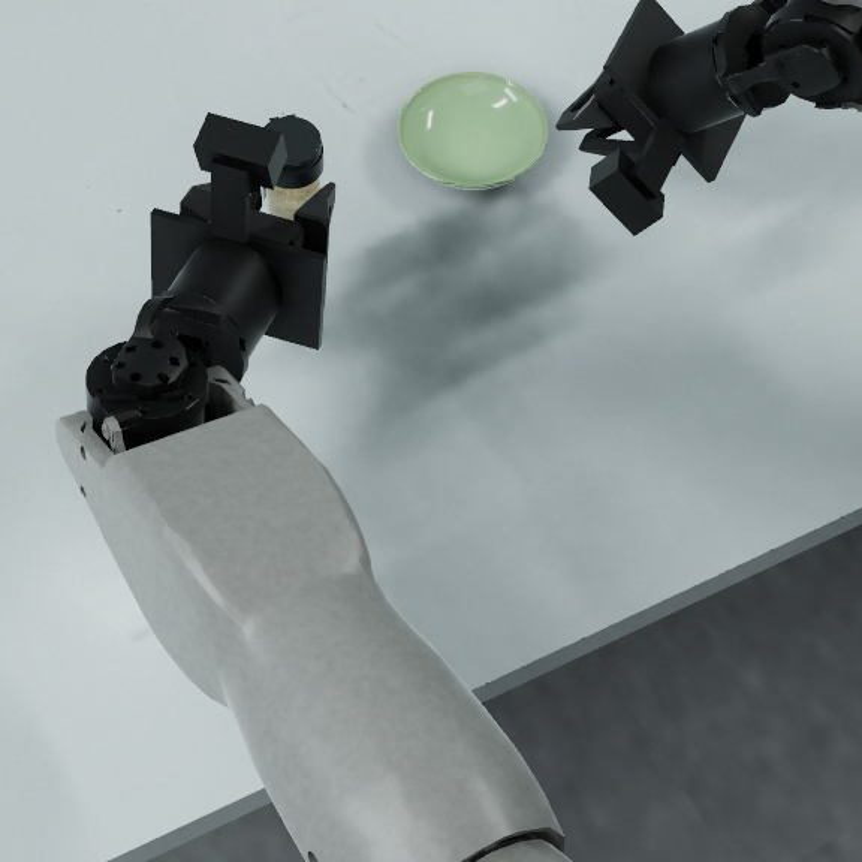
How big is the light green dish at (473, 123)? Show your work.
Real span ≈ 10.0 cm
Opposite edges: (398, 130), (547, 130)
Span in pixels = 547 − 398 = 149 px
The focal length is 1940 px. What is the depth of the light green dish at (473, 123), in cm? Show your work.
Depth = focal length × real span ÷ span in pixels = 1940 × 10.0 ÷ 149 = 130.2 cm
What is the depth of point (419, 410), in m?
1.20
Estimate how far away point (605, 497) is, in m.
1.17
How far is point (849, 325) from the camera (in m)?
1.25
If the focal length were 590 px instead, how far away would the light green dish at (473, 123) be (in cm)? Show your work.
Depth = focal length × real span ÷ span in pixels = 590 × 10.0 ÷ 149 = 39.6 cm
